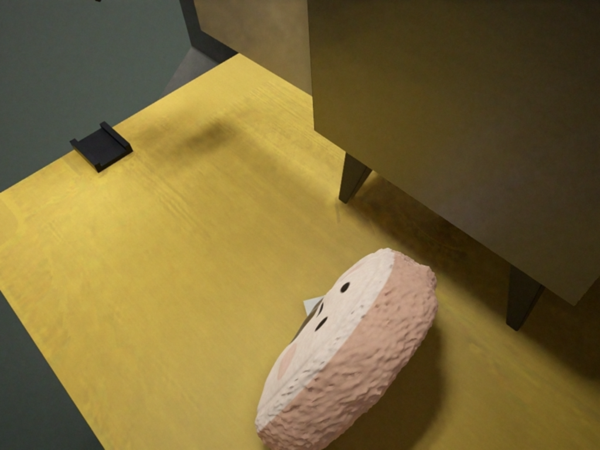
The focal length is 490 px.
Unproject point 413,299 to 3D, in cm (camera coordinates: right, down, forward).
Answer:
(9.4, 6.1, 40.3)

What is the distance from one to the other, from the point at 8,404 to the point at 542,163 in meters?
1.417

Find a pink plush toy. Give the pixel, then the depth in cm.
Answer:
(331,377), 38.8 cm

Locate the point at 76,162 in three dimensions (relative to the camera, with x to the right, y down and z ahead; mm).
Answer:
(-329, -93, 724)

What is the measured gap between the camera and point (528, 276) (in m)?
0.469

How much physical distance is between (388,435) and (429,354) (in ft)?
0.311

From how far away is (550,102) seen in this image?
31.8cm

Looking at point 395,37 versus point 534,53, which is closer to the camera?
point 534,53

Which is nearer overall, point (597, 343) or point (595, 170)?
point (595, 170)

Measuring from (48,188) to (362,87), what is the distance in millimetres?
486

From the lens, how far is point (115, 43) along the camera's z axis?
226.2 centimetres

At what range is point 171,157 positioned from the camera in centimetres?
71.7

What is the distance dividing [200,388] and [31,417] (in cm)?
100.3

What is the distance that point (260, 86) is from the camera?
80.2 centimetres

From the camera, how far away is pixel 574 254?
37.9cm

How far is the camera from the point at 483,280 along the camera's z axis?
1.852 ft

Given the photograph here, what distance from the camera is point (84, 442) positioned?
1215mm

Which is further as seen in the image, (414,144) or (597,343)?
(597,343)
